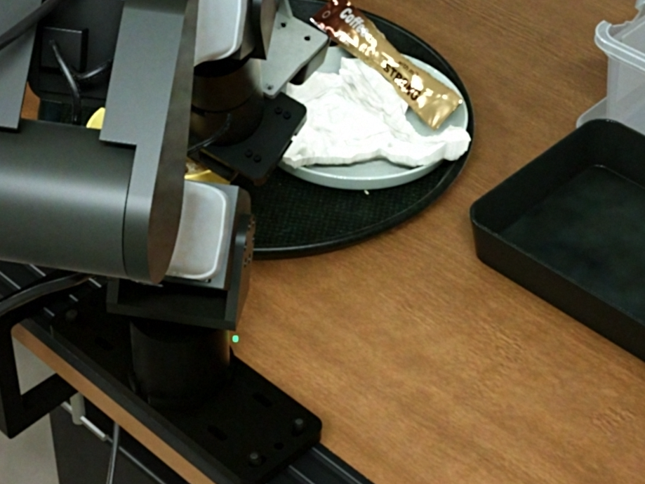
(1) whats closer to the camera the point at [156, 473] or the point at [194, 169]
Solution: the point at [194, 169]
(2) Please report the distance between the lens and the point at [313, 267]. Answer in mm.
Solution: around 1038 mm
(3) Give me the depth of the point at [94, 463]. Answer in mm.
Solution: around 1361 mm
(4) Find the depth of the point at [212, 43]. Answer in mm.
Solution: around 737 mm
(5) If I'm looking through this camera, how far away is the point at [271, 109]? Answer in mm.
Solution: around 960 mm
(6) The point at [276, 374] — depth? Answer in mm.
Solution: around 955 mm
